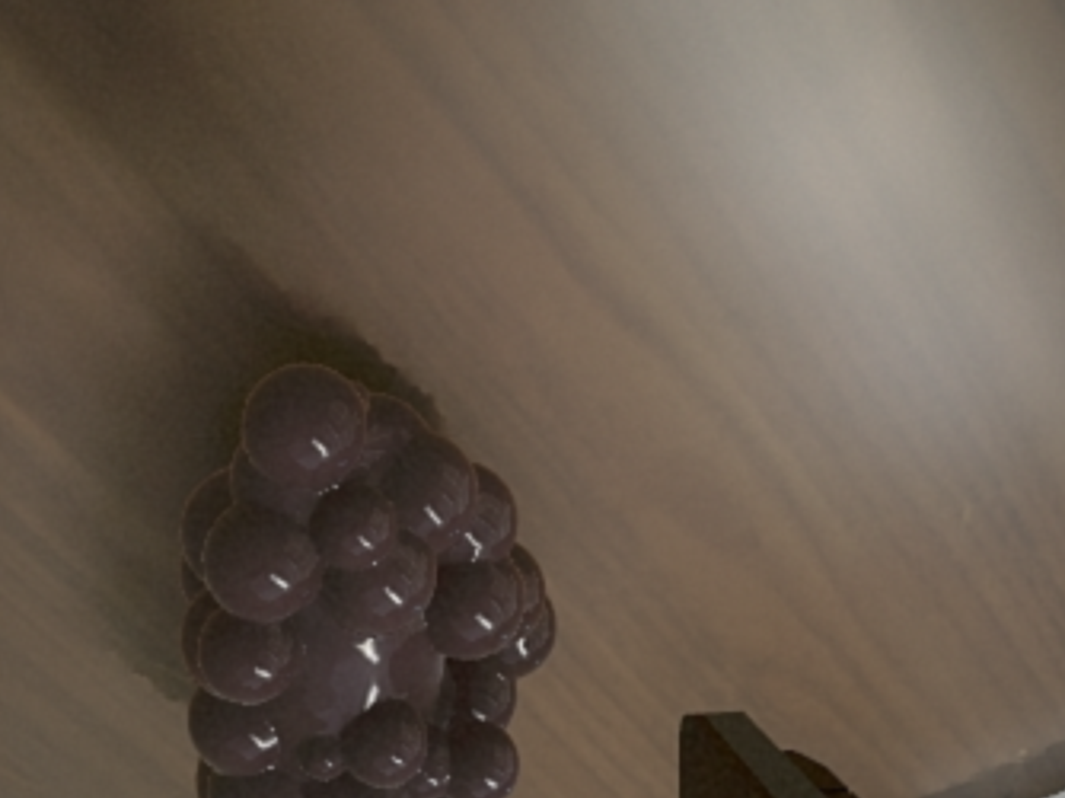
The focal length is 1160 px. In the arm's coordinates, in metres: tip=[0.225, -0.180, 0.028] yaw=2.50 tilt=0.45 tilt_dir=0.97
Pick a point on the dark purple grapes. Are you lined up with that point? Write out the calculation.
Dark purple grapes: pixel (326, 764)
Going straight down, the gripper lands at: (319, 516)
Gap right in the image ≈ -0.001 m
Gap up in the image ≈ -0.047 m
Image right, in the arm's axes = (cos(yaw), sin(yaw)) = (cos(2.50), sin(2.50)) = (-0.801, 0.598)
Image up, in the arm's axes = (-sin(yaw), cos(yaw)) = (-0.598, -0.801)
Move = gap right × image right + gap up × image up = -0.001 × (-0.801, 0.598) + (-0.047) × (-0.598, -0.801) = (0.029, 0.037) m
Goal = tip + move = (0.225, -0.180) + (0.029, 0.037) = (0.254, -0.143) m
Distance to move = √(0.029² + 0.037²) = 0.047 m
Lined up (within 0.02 m)? 0.047 ≥ 0.02, so no
